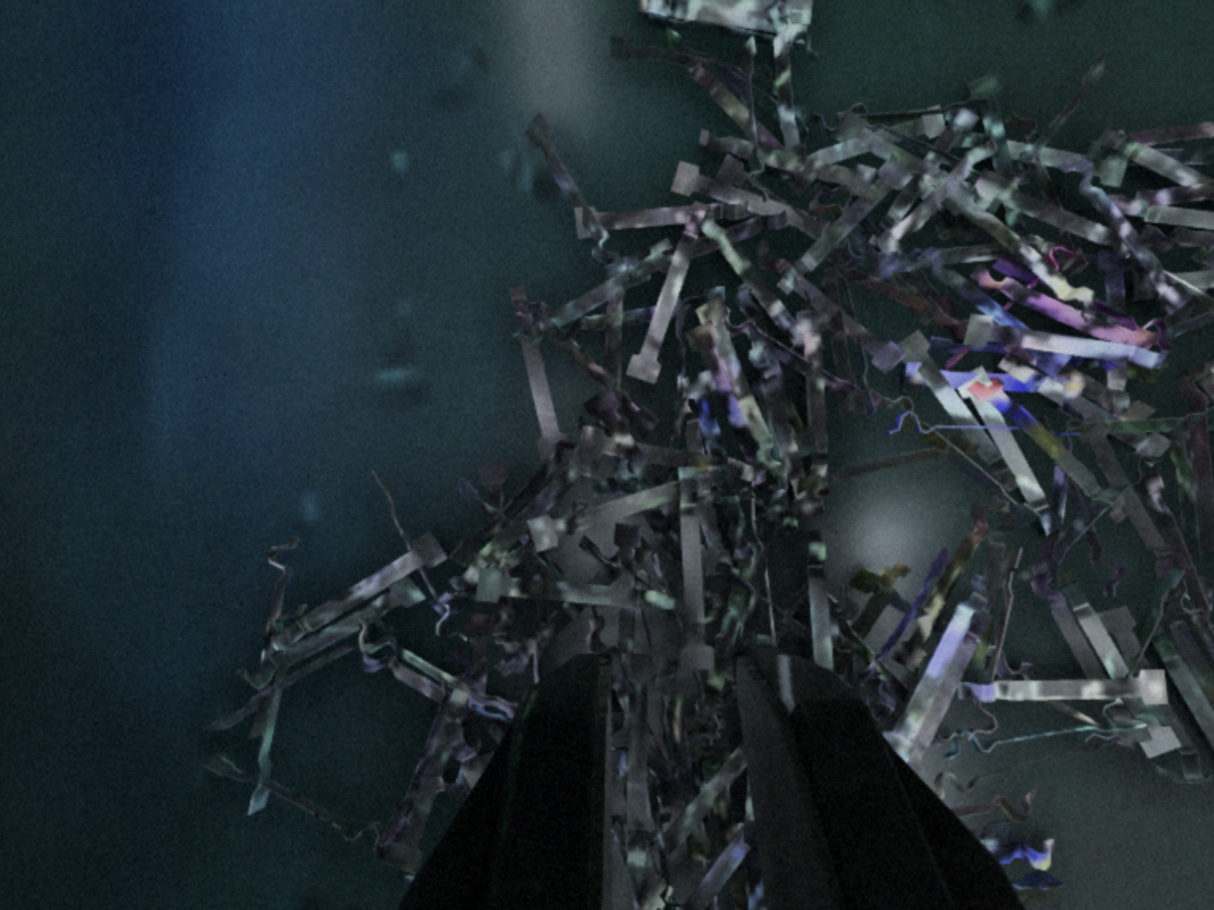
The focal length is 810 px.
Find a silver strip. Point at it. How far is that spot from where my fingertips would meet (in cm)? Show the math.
Where the fingertips would meet: at (677, 671), depth ≈ 10.7 cm
Silver strip: at (1145, 686), depth ≈ 13.1 cm
Ahead = object depth − fingertip depth = 13.1 − 10.7 = 2.4 cm
Right of the fingertips ≈ 7.6 cm
Down from the fingertips ≈ 0.9 cm
Total distance = √(ahead² + right² + down²) = √(2.4² + 7.6² + 0.9²) = 8.0 cm
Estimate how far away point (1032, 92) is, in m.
0.156
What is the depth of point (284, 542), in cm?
14.0
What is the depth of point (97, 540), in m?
0.139
